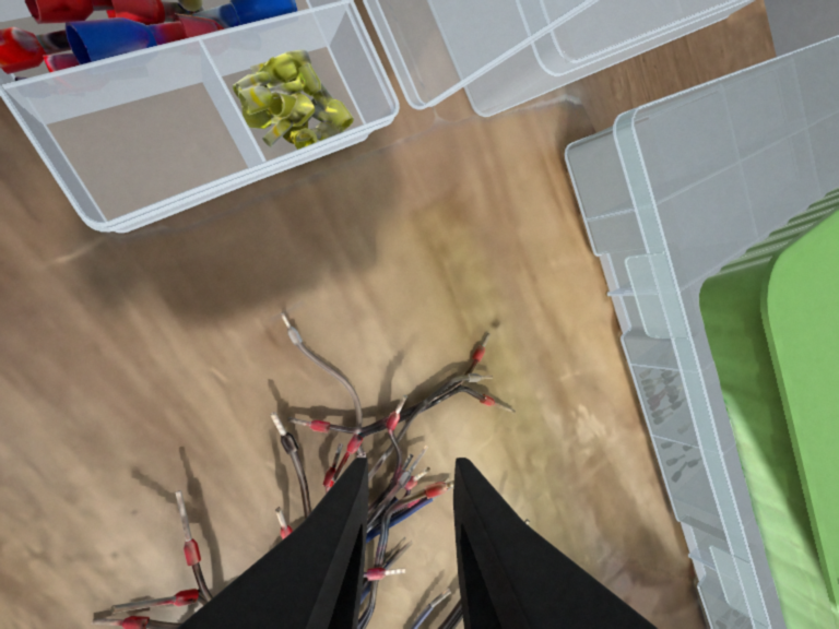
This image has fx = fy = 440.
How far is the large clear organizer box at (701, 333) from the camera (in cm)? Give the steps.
Physical size ≈ 29.1 cm
Endpoints: (701, 84), (701, 601)
Apparent size = 601 − 84 = 517 px
Depth = focal length × physical size ÷ apparent size = 440 × 29.1 ÷ 517 = 24.8 cm
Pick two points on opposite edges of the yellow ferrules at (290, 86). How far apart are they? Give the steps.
Physical size ≈ 2.9 cm
Endpoints: (240, 101), (318, 78)
Apparent size = √((318 − 240)² + (101 − 78)²) = 81 px
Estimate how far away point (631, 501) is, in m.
0.25
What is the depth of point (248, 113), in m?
0.14
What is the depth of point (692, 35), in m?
0.27
